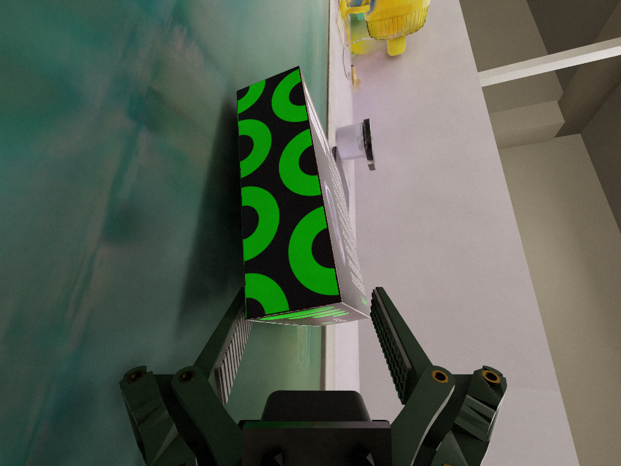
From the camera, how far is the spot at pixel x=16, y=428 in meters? about 0.089 m
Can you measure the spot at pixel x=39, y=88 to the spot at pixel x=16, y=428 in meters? about 0.122 m
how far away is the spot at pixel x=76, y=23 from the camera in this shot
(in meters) about 0.117 m
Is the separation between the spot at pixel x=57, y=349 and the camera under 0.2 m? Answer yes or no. yes
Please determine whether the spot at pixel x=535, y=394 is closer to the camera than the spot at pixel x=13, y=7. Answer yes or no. no
